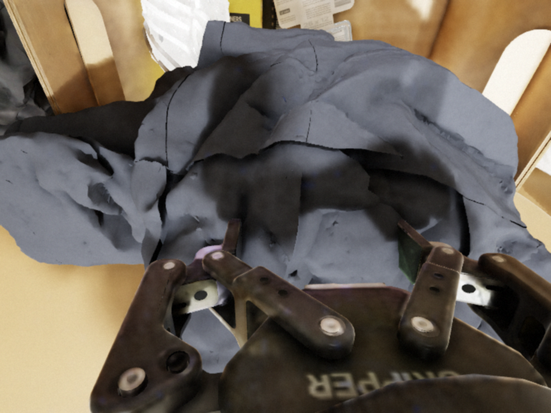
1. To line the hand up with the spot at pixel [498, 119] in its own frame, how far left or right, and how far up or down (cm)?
Right: 13.6 cm / up: 6.1 cm
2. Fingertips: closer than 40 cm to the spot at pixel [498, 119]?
Yes
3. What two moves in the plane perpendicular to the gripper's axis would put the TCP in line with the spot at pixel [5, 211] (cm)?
Left: 23.7 cm / down: 1.1 cm
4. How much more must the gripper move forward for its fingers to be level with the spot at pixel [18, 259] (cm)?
~9.3 cm
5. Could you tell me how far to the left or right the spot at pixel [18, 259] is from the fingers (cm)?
Left: 28.4 cm
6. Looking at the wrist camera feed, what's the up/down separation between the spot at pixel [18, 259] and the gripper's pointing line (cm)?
Down: 8.1 cm
